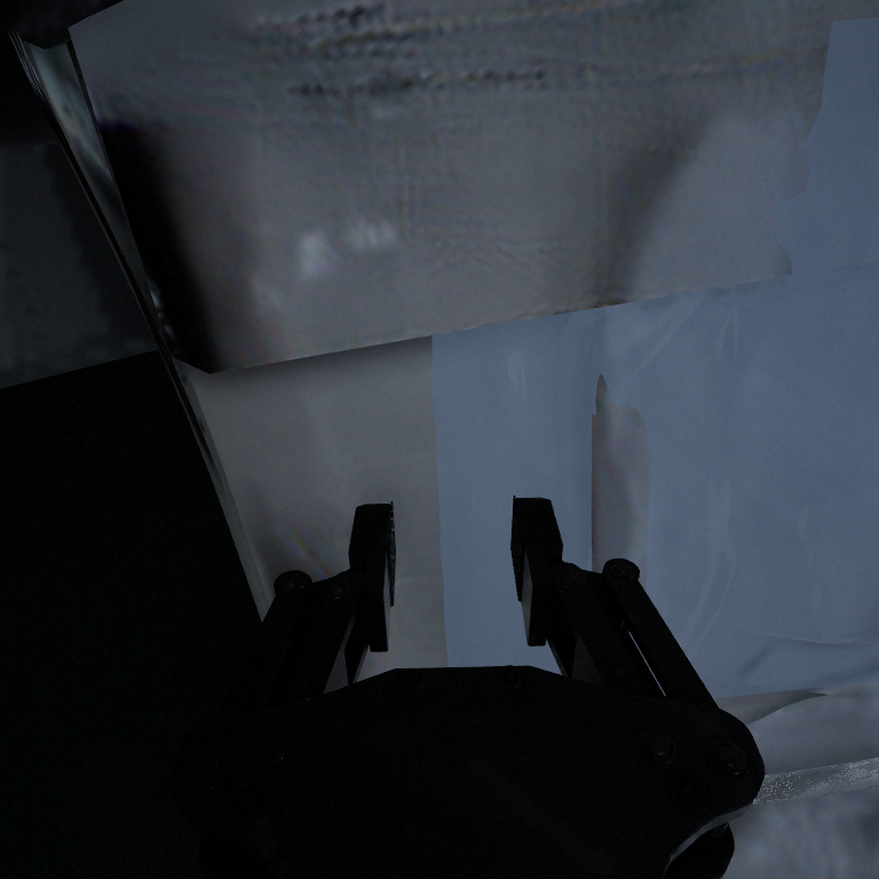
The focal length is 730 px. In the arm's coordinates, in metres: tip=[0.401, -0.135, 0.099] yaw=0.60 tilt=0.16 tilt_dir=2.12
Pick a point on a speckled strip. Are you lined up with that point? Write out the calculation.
Speckled strip: pixel (785, 783)
Going straight down, the gripper lands at: (447, 446)
Offset right in the image ≈ 0.117 m
Offset up in the image ≈ -0.134 m
Image right, in the arm's axes = (cos(yaw), sin(yaw)) = (cos(0.60), sin(0.60)) = (0.825, 0.565)
Image up, in the arm's axes = (-sin(yaw), cos(yaw)) = (-0.565, 0.825)
Move = offset right × image right + offset up × image up = 0.117 × (0.825, 0.565) + (-0.134) × (-0.565, 0.825) = (0.172, -0.044) m
New position = tip + move = (0.401, -0.135) + (0.172, -0.044) = (0.573, -0.179) m
Length of the move = √(0.172² + (-0.044)²) = 0.178 m
Lined up (within 0.02 m)? 0.178 ≥ 0.02, so no
